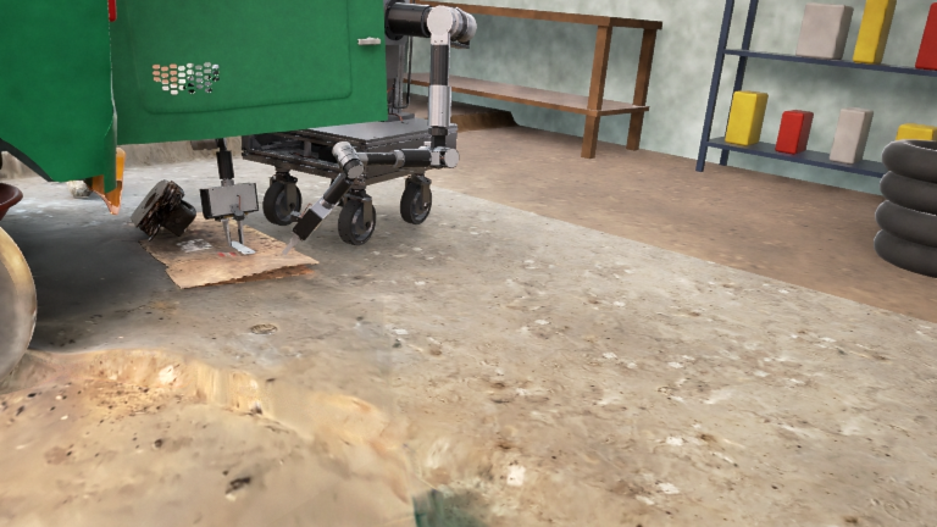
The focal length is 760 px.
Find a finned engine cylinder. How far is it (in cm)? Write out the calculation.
Location: (147, 217)
Edges: (145, 232), (184, 194)
Apparent size = √((184 − 145)² + (232 − 194)²) = 54 px
True size ≈ 16.6 cm
Distance = focal length × true size / apparent size = 760 × 16.6 / 54 = 233.6 cm
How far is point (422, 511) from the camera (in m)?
1.299
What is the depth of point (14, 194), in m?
2.236
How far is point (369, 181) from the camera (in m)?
2.298
